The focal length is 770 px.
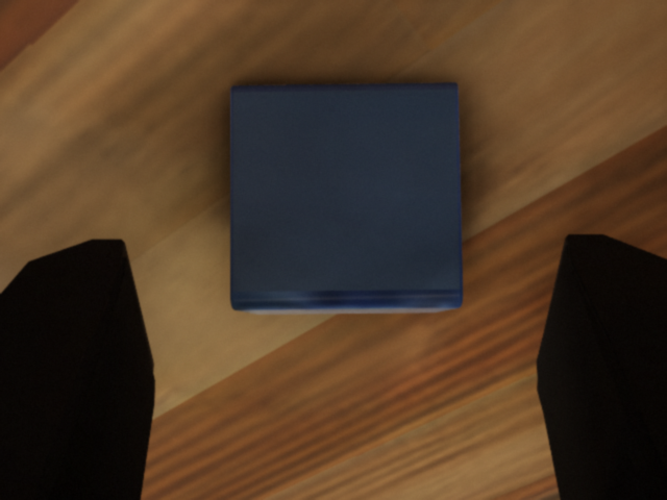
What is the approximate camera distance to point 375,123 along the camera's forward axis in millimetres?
97

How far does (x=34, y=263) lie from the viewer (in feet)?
0.264

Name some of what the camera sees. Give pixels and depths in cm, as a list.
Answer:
- blue block (365, 219): 9.6 cm

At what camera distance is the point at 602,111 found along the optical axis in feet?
0.332

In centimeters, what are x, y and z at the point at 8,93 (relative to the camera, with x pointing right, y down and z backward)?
(-4.2, -2.0, -10.0)

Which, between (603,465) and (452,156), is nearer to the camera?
(603,465)

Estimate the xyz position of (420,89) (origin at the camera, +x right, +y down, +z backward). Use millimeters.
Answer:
(11, -20, -98)

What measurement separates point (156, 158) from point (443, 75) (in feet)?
0.132

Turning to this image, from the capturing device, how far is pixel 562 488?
8.3 cm

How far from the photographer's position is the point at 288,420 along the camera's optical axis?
14.2 centimetres

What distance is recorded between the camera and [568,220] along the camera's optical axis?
11.2cm

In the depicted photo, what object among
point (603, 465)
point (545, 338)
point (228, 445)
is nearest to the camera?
point (603, 465)

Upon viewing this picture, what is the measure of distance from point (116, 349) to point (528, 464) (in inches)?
3.99

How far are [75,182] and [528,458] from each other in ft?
0.322

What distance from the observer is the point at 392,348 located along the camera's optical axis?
130mm

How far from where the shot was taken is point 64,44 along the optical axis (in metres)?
0.095

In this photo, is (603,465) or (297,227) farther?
(297,227)

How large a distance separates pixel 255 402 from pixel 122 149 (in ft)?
0.182
